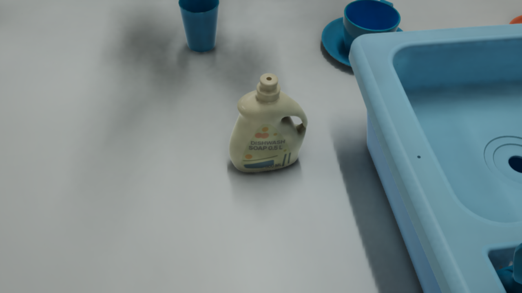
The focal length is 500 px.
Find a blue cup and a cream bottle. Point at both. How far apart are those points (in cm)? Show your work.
Blue cup: at (198, 10), depth ≈ 53.9 cm
Cream bottle: at (254, 131), depth ≈ 39.3 cm
Difference across the image ≈ 14.8 cm
Depth difference = 53.9 − 39.3 = 14.6 cm
Straight-line distance = √(difference across the image² + depth difference²) = √(14.8² + 14.6²) = 20.8 cm
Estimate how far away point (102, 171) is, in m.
0.428
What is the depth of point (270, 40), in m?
0.561
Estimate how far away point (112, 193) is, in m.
0.413
